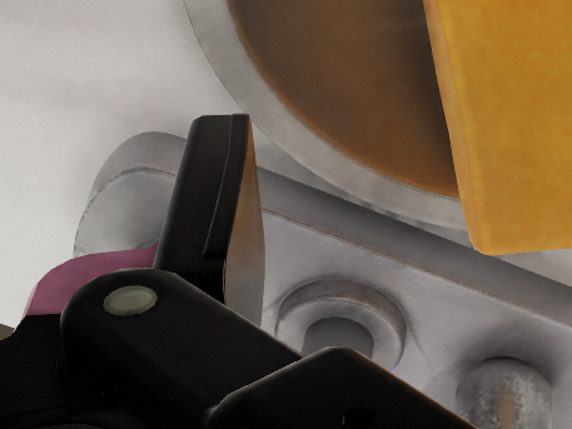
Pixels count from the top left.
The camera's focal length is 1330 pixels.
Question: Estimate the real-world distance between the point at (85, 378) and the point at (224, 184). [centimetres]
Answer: 3.0 centimetres

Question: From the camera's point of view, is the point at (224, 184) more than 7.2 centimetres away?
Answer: Yes

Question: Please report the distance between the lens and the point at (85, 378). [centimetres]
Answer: 11.3 centimetres

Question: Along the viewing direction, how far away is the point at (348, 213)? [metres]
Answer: 0.362 metres

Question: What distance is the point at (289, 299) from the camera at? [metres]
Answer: 0.368 metres

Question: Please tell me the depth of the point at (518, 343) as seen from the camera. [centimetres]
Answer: 37.1 centimetres

